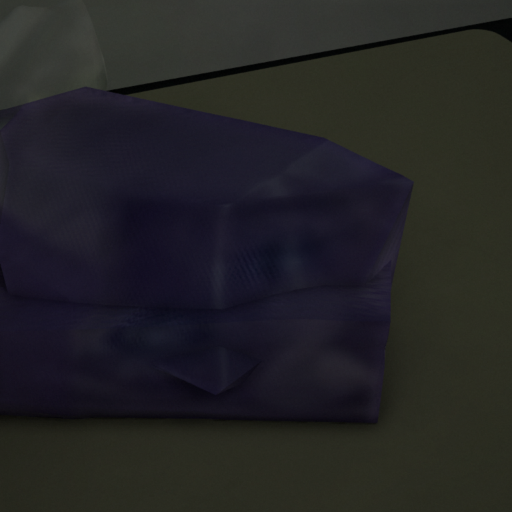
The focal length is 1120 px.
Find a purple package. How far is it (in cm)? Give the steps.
Pixel: (149, 311)
Opposite edges: (203, 418), (207, 112)
Size in the image = √((207 − 203)² + (418 − 112)²) = 306 px
Real size ≈ 9.3 cm
Distance = focal length × real size ÷ size in the image = 1120 × 9.3 ÷ 306 = 34.0 cm
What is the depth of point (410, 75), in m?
0.535
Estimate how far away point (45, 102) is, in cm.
35.6
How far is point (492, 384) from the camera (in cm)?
35.0
